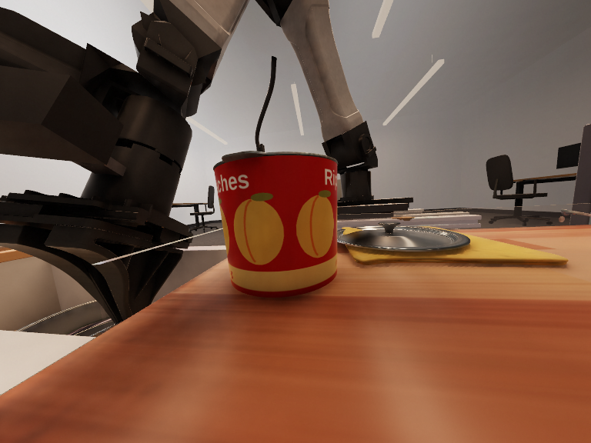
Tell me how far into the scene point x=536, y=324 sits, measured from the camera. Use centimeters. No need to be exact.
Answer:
It's 5 centimeters away.
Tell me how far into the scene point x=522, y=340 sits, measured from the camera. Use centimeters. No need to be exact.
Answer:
It's 4 centimeters away.
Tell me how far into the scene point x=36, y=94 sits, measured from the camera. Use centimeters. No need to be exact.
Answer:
It's 7 centimeters away.
